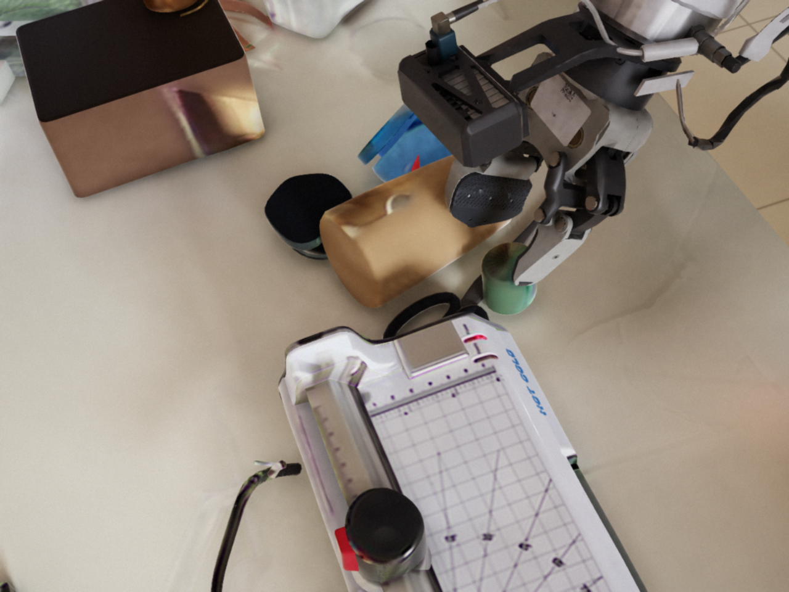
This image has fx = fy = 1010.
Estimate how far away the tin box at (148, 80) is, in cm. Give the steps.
True size ≈ 15.3 cm
Edges: (36, 116), (244, 51)
Apparent size = sqrt((244 - 36)^2 + (116 - 51)^2) = 218 px
Depth = focal length * true size / apparent size = 1010 * 15.3 / 218 = 70.9 cm
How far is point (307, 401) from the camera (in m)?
0.541
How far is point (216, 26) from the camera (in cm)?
75.4
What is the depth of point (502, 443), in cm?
51.2
